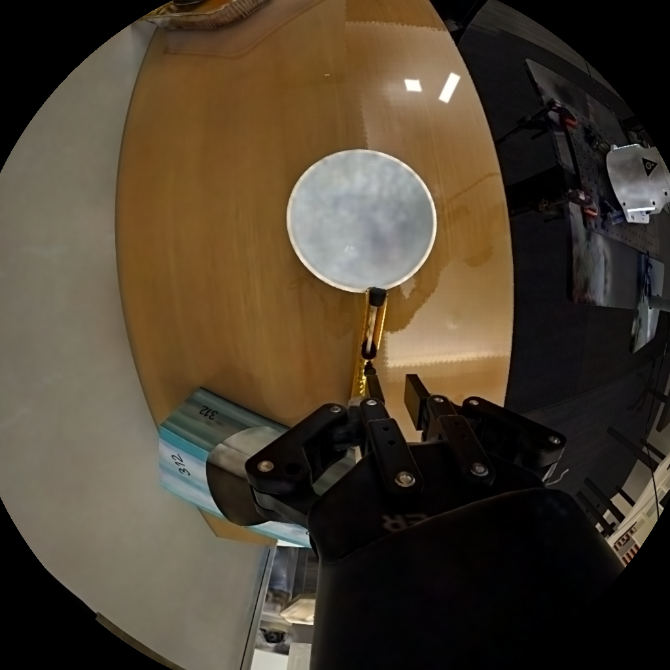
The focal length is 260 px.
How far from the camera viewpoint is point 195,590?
0.898 feet

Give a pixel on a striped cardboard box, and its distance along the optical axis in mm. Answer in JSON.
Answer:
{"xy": [193, 440], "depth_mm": 220}

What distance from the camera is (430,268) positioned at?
0.877 feet

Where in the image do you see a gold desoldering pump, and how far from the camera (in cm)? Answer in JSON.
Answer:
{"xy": [365, 347], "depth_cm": 24.6}

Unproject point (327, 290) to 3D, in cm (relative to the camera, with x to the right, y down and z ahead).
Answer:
(-0.8, -4.9, 27.6)

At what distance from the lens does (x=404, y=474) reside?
6.8cm

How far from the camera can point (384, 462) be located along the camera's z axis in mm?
74

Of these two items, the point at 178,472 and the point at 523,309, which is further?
the point at 523,309

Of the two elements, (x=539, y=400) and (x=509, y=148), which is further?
(x=539, y=400)

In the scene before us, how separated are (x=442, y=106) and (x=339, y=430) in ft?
1.24

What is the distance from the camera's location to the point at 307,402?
309 mm

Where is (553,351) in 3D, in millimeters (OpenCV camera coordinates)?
(1263, 93, 1107)

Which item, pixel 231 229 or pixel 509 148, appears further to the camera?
pixel 509 148

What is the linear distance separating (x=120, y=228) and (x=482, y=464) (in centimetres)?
45.4

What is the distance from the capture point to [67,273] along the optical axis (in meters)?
0.19

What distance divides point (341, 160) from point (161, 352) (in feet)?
1.06

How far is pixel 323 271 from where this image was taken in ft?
0.71

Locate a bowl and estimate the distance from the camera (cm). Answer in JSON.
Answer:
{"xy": [376, 200], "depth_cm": 23.6}

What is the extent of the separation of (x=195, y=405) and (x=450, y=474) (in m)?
0.29

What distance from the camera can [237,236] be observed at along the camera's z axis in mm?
263
